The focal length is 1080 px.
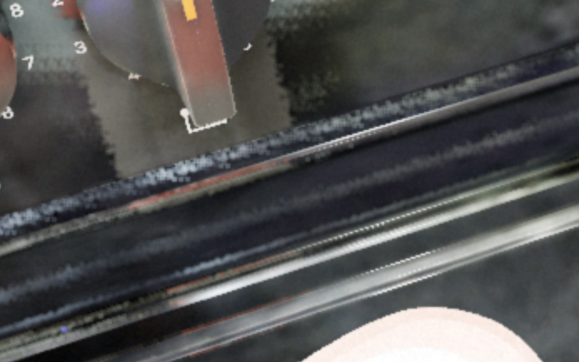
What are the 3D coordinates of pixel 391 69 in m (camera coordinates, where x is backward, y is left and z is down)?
(-0.357, -0.034, -0.037)

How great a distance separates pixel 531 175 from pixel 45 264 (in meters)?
0.226

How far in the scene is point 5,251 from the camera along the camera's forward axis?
0.415 meters

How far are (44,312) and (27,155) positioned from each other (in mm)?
148

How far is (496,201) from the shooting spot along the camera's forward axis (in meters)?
0.506

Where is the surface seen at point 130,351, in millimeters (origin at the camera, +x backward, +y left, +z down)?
(-481, 70, 75)

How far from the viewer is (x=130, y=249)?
444 millimetres

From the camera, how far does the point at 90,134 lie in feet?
1.113

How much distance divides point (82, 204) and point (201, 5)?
0.399ft

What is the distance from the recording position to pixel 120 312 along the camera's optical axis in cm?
48.5

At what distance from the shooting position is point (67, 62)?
318 mm

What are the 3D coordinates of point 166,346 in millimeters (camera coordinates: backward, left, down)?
(-481, 54, 73)

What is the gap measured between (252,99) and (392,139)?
102 mm

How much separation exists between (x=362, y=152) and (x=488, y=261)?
106 mm

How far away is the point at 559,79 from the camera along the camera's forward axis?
0.439m

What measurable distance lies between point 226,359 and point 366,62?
18.9 centimetres

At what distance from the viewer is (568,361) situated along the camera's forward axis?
1.572 feet

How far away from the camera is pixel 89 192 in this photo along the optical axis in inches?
14.15
